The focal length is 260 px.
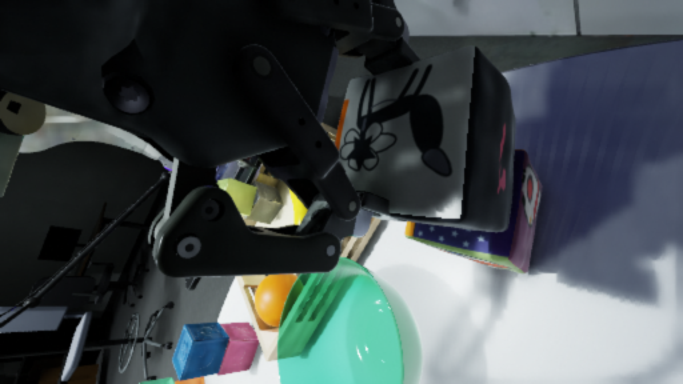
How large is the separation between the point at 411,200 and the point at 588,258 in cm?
17.8

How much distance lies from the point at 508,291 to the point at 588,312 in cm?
4.9

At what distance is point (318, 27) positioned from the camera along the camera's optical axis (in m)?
0.089

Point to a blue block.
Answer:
[196, 354]

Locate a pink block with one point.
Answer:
[238,350]

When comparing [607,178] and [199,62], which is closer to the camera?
[199,62]

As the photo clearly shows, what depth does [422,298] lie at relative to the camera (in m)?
0.265

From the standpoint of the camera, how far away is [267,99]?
7.1 centimetres

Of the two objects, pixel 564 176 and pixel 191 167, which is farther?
pixel 564 176

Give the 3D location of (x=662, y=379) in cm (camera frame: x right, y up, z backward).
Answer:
(19.3, -11.3, -15.3)

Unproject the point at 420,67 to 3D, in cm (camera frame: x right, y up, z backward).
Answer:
(3.8, 5.9, -12.1)

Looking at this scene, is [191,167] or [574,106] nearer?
[191,167]

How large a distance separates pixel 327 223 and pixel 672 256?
0.752ft

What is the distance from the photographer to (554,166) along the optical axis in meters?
0.220

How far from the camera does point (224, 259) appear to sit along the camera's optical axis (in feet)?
0.229

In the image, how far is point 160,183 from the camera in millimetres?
1050

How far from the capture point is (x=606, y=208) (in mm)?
191

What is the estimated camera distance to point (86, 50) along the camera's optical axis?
0.044 metres

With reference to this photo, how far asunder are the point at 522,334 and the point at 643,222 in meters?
0.116
